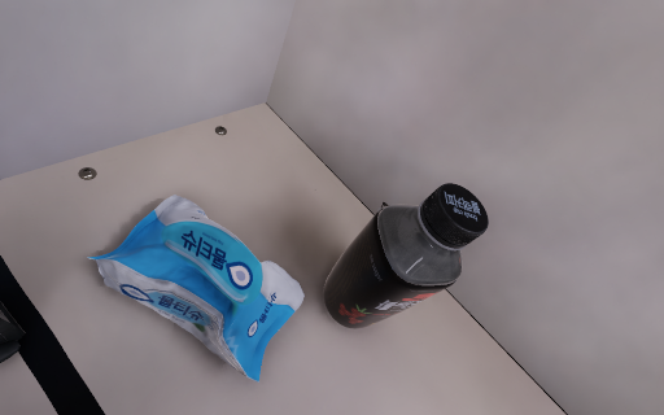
**Estimate depth: the dark bottle at (370,285). [mm]**
236

**Estimate depth: the spot at (182,401). [mm]**
227

**Estimate depth: the spot at (232,75). [mm]**
360

**Estimate depth: the spot at (659,30). [mm]**
191

